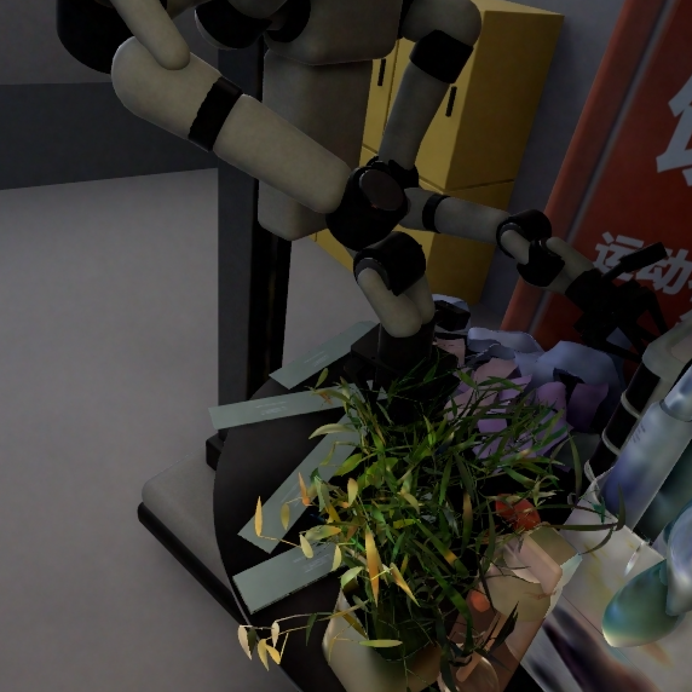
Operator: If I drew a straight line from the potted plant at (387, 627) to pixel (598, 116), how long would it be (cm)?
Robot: 88.1
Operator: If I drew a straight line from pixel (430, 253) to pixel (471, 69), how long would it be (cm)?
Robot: 67.9
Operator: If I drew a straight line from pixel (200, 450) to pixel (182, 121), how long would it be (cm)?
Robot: 116.6
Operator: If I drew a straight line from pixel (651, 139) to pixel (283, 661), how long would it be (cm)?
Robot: 92.3
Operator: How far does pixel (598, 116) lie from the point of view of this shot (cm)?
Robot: 101.0
